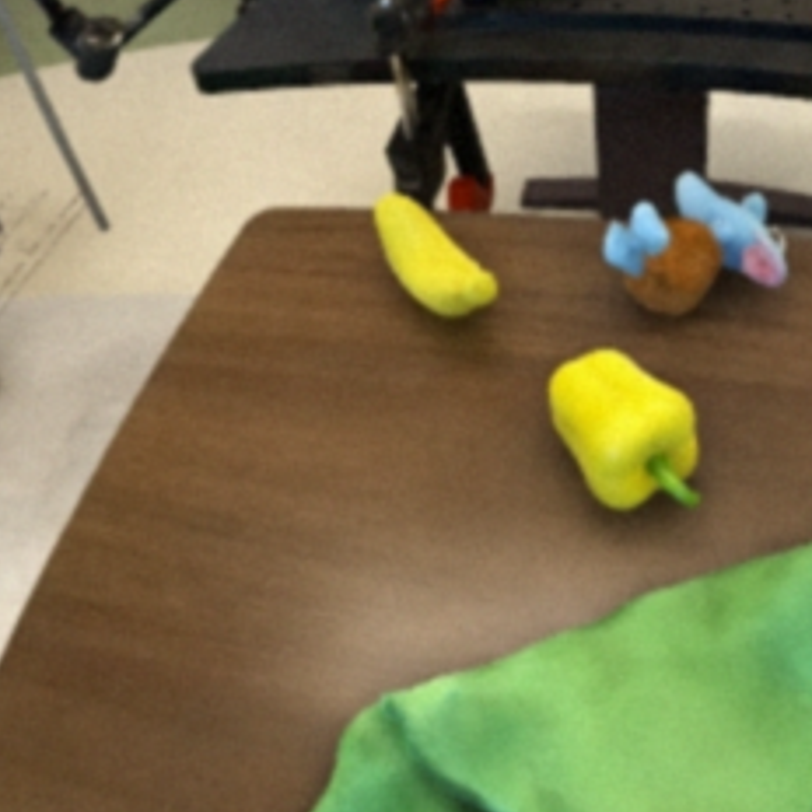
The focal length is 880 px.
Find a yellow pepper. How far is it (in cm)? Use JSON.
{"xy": [589, 400], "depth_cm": 32.4}
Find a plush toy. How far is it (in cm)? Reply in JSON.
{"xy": [680, 264], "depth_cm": 37.4}
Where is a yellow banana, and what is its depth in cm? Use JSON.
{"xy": [425, 253], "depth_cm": 40.6}
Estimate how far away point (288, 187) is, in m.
1.738
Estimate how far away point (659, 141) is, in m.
0.571
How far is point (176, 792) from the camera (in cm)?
28.9
